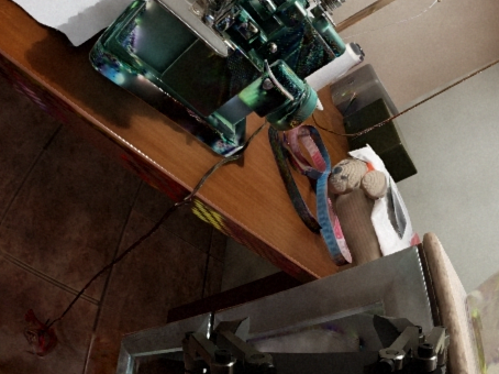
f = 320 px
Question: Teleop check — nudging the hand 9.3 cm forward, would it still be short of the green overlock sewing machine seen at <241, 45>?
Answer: no

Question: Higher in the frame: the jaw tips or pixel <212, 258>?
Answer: pixel <212, 258>

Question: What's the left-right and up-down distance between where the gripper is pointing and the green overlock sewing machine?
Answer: 6.3 cm to the left / 24.5 cm up

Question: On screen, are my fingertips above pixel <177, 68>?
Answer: no

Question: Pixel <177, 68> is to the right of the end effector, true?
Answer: no

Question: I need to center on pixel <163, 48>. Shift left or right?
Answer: left

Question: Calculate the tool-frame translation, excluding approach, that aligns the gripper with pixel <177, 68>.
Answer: 13.1 cm to the left / 22.8 cm up

